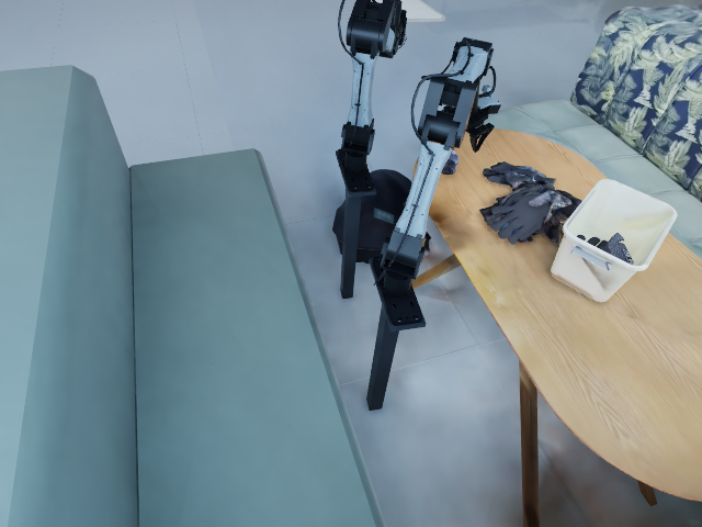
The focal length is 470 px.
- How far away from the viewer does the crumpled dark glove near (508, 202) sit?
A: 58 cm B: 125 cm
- B: 125 cm
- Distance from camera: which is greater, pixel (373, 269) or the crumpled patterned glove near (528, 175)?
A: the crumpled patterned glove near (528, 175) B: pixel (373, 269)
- A: the crumpled patterned glove near (528, 175)
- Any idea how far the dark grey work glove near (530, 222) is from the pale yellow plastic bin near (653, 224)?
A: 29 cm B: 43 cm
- A: 29 cm
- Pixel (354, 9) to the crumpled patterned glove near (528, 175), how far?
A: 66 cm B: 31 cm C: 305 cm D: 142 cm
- A: 66 cm
